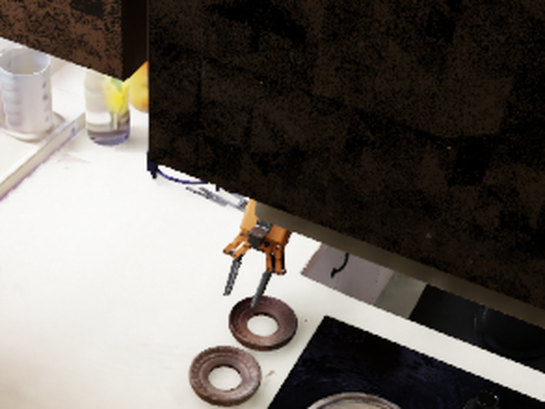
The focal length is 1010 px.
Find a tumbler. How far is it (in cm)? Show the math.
Position in the image: (32, 110)
Opposite edges: (1, 93), (52, 89)
Apparent size = √((52 − 1)² + (93 − 89)²) = 51 px
True size ≈ 9.5 cm
Distance = focal length × true size ÷ apparent size = 1010 × 9.5 ÷ 51 = 188.1 cm
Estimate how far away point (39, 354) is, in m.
1.687
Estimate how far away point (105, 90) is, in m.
1.970
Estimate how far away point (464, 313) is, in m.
2.383
